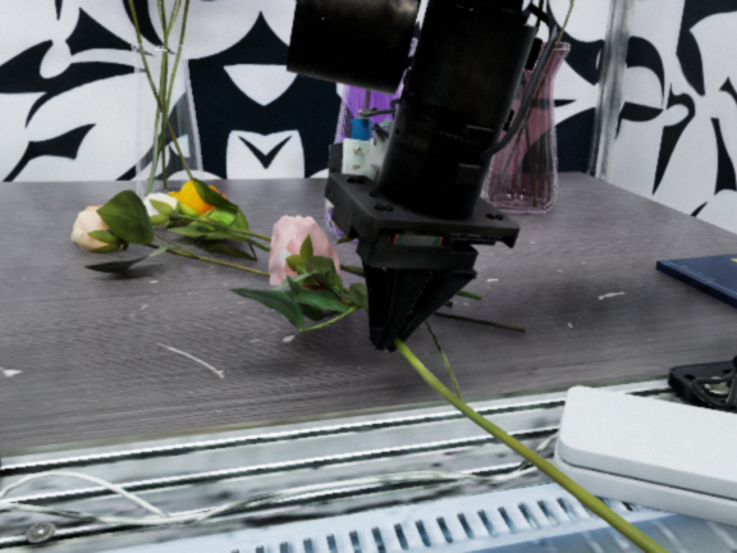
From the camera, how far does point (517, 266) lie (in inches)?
27.63

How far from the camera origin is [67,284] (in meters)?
0.630

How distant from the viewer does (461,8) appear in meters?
0.327

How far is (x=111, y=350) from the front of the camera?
511mm

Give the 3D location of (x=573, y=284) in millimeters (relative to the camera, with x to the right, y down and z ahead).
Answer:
(201, 8, 656)

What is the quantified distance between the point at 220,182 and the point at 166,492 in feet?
2.437

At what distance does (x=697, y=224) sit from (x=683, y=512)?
0.632m

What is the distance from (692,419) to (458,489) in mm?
141

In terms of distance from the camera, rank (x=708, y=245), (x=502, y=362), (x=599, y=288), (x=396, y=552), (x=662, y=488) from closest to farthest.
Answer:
(x=396, y=552)
(x=662, y=488)
(x=502, y=362)
(x=599, y=288)
(x=708, y=245)

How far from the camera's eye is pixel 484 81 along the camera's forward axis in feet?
1.108

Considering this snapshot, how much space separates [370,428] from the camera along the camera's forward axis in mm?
425

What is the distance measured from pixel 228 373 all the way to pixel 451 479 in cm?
19.0

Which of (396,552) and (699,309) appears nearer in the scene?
(396,552)

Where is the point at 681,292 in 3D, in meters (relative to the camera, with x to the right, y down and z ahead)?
(0.303, 0.015, 0.642)

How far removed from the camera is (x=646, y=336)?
1.796 ft

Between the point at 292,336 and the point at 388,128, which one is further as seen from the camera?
the point at 292,336

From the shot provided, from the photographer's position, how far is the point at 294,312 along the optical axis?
0.442 meters
